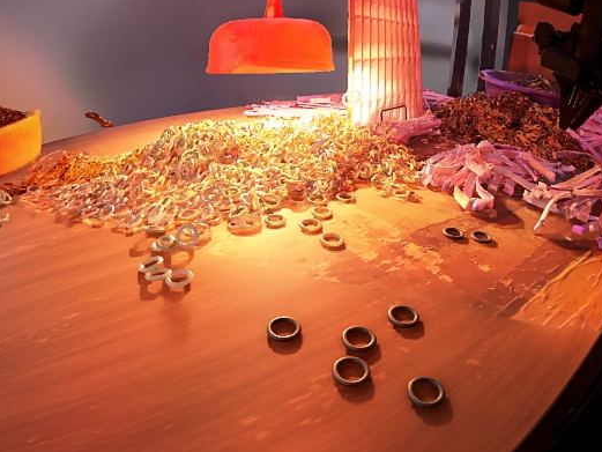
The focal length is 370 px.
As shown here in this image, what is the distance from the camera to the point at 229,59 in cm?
61.1

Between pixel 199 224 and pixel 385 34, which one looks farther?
pixel 385 34

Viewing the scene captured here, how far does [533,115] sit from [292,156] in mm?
778

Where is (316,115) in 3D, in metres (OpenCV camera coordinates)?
(0.028, -0.217, 0.704)

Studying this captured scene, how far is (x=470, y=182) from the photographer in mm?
585

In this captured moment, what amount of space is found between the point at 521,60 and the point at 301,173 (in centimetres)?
131.1

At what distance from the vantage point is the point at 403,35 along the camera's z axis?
802mm

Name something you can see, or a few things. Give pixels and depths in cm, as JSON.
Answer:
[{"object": "red-orange dome", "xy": [265, 50], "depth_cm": 59.4}]

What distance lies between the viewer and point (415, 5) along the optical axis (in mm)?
825

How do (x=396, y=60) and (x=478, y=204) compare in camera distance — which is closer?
(x=478, y=204)

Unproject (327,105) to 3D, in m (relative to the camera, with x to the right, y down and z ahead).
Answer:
(0.082, -0.378, 1.125)

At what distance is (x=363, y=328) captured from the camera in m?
0.296

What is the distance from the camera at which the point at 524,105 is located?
0.923 metres

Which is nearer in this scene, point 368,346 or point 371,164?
point 368,346

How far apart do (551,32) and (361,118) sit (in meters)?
0.437

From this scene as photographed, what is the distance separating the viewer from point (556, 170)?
2.287 ft

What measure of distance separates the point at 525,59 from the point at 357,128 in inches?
43.85

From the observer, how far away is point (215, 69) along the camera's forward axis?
63.4cm
